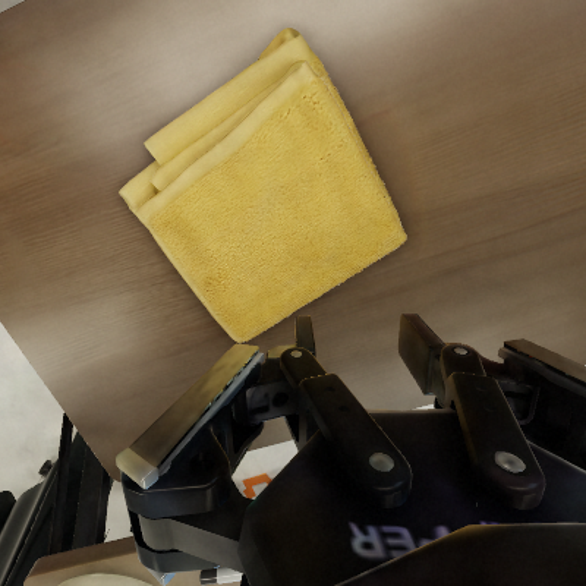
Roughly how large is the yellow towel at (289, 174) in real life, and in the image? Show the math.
Physical span ≈ 18.8 cm
Endpoints: (170, 262), (355, 127)
Apparent span = √((355 − 170)² + (262 − 127)²) = 229 px
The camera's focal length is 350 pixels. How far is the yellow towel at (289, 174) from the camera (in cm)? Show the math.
Distance from the camera = focal length × physical span / apparent span = 350 × 18.8 / 229 = 28.7 cm
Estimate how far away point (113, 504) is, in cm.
147.1
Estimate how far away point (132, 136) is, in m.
0.280
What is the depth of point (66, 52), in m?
0.259
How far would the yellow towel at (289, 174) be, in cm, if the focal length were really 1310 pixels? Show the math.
Distance from the camera = focal length × physical span / apparent span = 1310 × 18.8 / 229 = 107.5 cm
